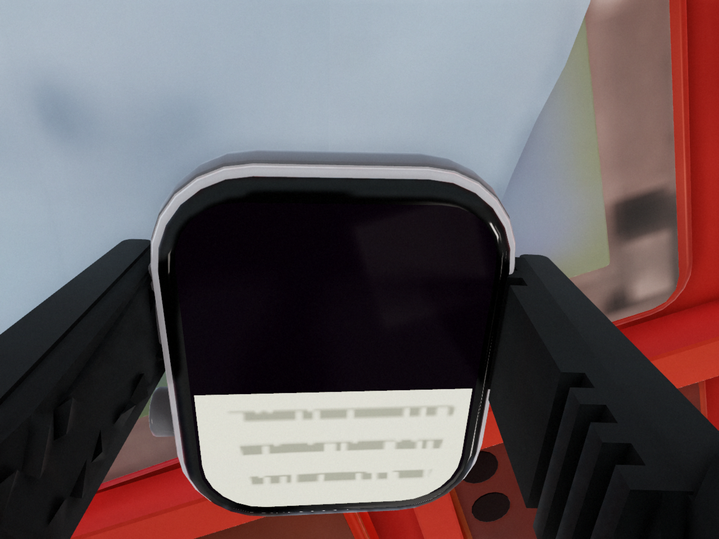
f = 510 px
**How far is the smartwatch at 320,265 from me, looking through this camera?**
5.6cm

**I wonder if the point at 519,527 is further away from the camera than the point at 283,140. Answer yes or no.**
yes

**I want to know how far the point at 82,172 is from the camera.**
9.3cm

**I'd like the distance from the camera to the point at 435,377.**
6.3cm

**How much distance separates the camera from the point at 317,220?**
5.3cm

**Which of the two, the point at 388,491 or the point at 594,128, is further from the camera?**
the point at 594,128

